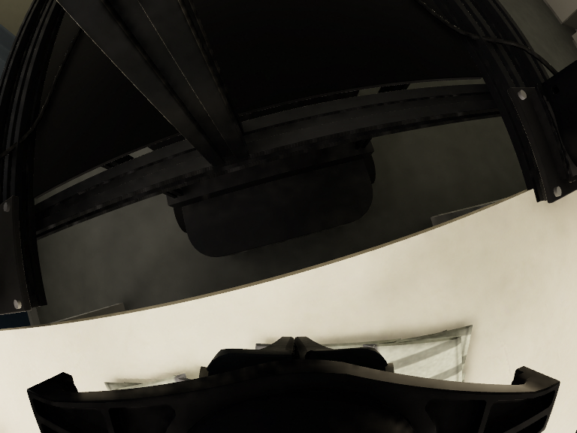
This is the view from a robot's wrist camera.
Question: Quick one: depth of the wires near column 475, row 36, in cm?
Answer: 18.9 centimeters

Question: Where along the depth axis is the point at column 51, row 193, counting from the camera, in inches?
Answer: 38.3 inches

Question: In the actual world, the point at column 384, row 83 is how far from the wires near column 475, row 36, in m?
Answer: 0.135 meters

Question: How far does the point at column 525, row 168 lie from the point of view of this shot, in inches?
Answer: 7.5 inches

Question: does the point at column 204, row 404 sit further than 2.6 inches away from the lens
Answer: no

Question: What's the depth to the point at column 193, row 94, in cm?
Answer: 11.2 centimeters

